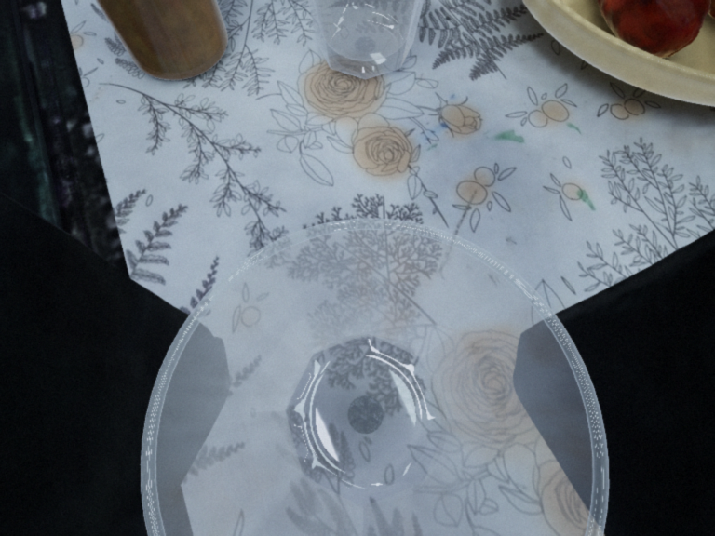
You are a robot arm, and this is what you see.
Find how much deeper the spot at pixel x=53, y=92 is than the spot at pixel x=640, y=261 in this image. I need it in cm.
approx. 4.6 cm
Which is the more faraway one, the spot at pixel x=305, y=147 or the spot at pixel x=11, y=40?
the spot at pixel x=11, y=40
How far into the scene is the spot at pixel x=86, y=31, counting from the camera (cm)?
approx. 20.1 cm
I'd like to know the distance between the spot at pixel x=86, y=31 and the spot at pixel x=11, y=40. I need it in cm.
approx. 3.9 cm
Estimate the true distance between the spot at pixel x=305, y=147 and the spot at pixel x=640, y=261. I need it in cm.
approx. 14.5 cm
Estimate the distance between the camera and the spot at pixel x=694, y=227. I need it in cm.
approx. 15.9 cm
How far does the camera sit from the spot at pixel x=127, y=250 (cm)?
approx. 15.5 cm
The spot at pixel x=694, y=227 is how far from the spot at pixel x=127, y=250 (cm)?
approx. 22.8 cm
